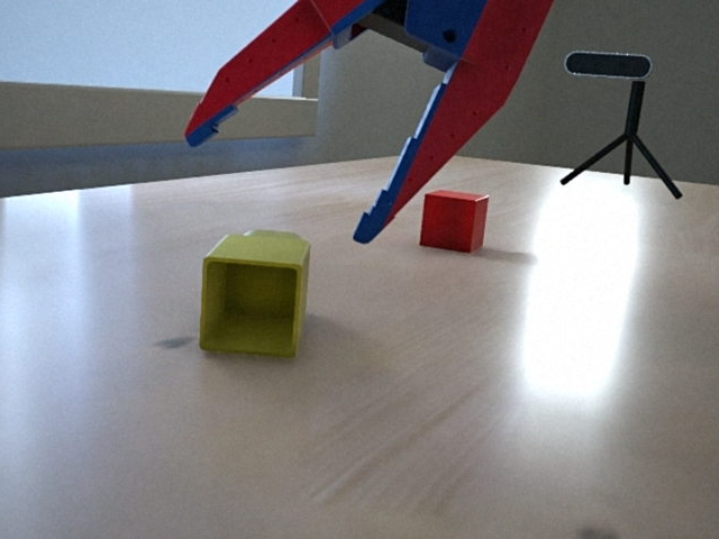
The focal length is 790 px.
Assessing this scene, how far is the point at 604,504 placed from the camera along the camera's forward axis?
17.7 cm

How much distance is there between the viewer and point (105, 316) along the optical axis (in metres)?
0.278

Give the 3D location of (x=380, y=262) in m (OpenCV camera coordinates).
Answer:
(0.011, -0.004, 0.408)

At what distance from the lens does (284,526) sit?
156 mm

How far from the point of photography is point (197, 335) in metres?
0.266

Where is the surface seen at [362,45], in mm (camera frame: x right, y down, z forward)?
(5, -394, 1385)

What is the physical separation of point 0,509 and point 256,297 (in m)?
0.142

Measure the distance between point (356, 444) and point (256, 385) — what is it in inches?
1.73

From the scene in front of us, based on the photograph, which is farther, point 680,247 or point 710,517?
point 680,247

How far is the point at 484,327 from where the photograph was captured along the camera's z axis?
0.307m

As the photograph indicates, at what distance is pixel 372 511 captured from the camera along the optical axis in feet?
0.541

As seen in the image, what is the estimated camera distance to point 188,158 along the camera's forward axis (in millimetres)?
952

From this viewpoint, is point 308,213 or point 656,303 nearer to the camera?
point 656,303

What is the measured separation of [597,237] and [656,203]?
27.9cm

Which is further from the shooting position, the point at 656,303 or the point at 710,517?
the point at 656,303

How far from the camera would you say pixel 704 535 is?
168mm

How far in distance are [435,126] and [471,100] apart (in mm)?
14

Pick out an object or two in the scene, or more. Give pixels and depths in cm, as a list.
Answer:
- hollow yellow block [234, 317]: 28.4 cm
- red cube [460, 224]: 44.8 cm
